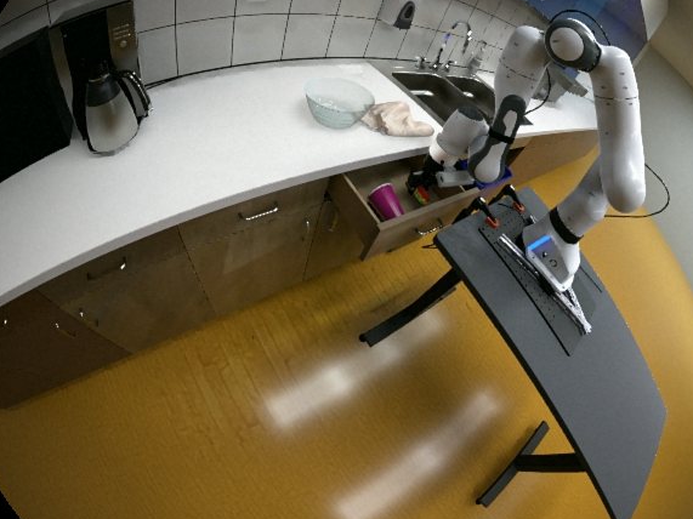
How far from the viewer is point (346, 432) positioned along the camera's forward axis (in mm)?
1174

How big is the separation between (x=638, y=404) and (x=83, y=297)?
5.943 ft

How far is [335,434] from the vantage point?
3.802ft

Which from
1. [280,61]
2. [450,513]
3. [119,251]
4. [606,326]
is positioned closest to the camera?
[119,251]

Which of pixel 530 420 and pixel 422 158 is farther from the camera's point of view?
pixel 530 420

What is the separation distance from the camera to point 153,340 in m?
1.016

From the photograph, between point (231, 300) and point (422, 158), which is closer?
point (422, 158)

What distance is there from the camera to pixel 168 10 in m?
0.559

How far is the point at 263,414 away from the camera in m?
1.136

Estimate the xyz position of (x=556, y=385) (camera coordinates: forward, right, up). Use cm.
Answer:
(58.8, 53.7, -33.0)

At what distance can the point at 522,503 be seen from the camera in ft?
3.531

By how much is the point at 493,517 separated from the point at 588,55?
6.320 feet

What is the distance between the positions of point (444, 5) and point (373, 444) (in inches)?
82.33

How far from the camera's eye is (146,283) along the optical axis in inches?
28.20

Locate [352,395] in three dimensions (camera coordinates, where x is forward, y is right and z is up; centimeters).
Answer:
(126.6, 2.3, -62.4)

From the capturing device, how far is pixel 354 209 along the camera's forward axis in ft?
2.672

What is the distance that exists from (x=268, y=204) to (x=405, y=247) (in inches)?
45.09
